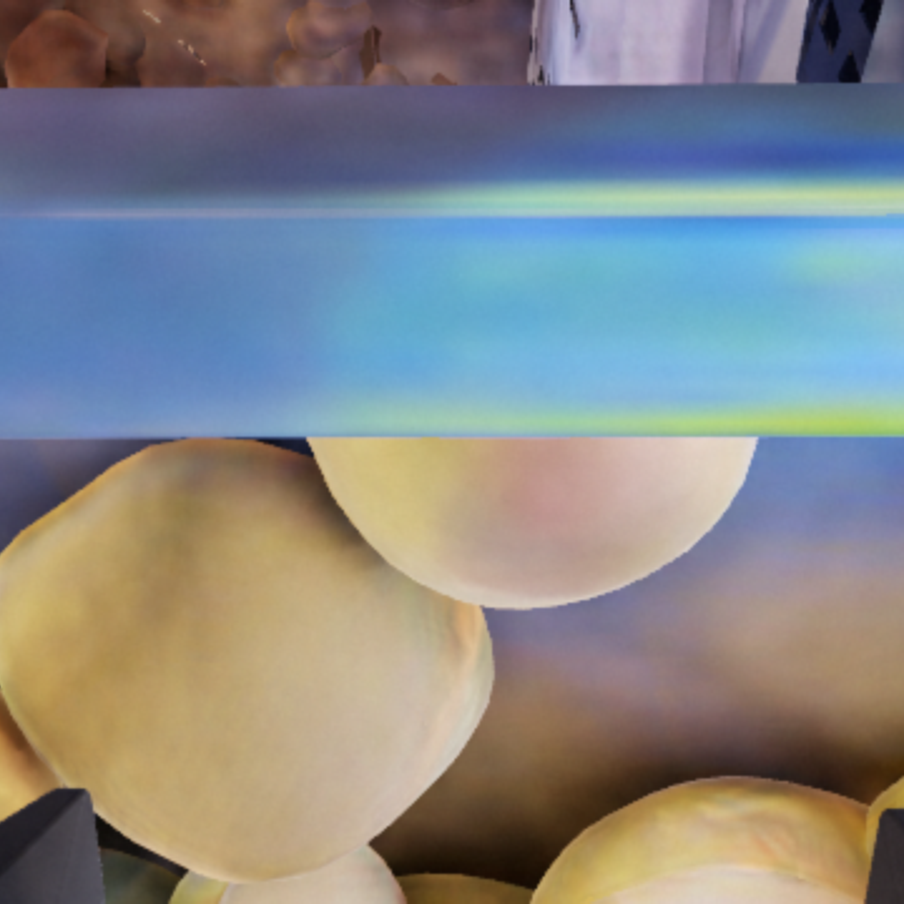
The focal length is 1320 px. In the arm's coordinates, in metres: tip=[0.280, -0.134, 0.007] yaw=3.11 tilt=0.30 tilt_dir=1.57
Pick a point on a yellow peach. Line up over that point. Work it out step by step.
Yellow peach: pixel (310, 726)
Spot straight below the gripper: (488, 544)
Offset right in the picture ~ -0.021 m
Offset up in the picture ~ -0.029 m
Picture right, in the arm's axes = (cos(yaw), sin(yaw)) = (cos(3.11), sin(3.11)) = (-1.000, 0.032)
Picture up, in the arm's axes = (-sin(yaw), cos(yaw)) = (-0.032, -1.000)
Move = offset right * picture right + offset up * picture up = -0.021 * (-1.000, 0.032) + (-0.029) * (-0.032, -1.000) = (0.022, 0.028) m
Goal = tip + move = (0.280, -0.134) + (0.022, 0.028) = (0.302, -0.106) m
Length of the move = sqrt(0.022**2 + 0.028**2) = 0.036 m
Lined up before the move (within 0.02 m)? 0.036 >= 0.02, so no
